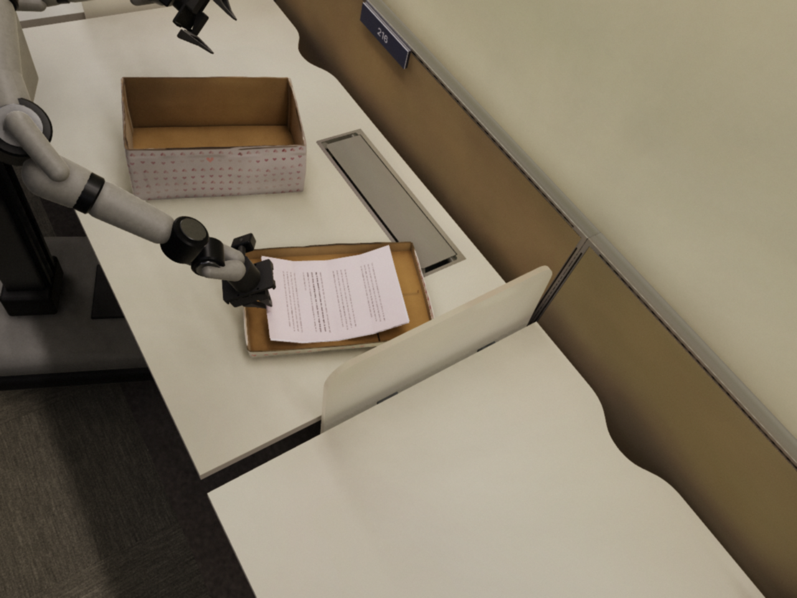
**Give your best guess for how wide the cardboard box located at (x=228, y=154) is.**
0.29m

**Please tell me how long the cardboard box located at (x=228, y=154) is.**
0.42m

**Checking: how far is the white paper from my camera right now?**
1.35m

